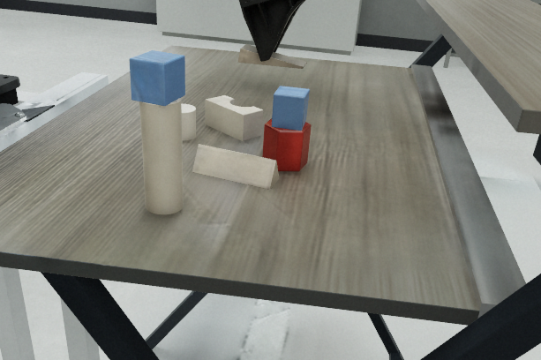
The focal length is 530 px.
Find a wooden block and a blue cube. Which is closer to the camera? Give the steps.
Wooden block: pixel (229, 116), depth: about 55.3 cm
Blue cube: pixel (161, 73), depth: about 35.5 cm
Comparison: 35.5 < 55.3
Answer: blue cube
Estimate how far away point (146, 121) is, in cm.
37.6
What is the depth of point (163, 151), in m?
0.384
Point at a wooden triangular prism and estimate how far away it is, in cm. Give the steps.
Location: (258, 166)
Endpoints: (195, 157), (278, 176)
Span in the image = sqrt((278 - 195)^2 + (176 - 157)^2) = 85 px
Actual span: about 7.8 cm
Depth = focal length * actual span / span in the image = 530 * 7.8 / 85 = 48.6 cm
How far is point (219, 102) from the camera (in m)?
0.567
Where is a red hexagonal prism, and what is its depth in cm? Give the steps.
Location: (276, 139)
Endpoints: (263, 143), (308, 148)
Span in the image = sqrt((308 - 263)^2 + (148 - 143)^2) = 45 px
Actual span: about 4.3 cm
Depth = focal length * actual span / span in the image = 530 * 4.3 / 45 = 50.6 cm
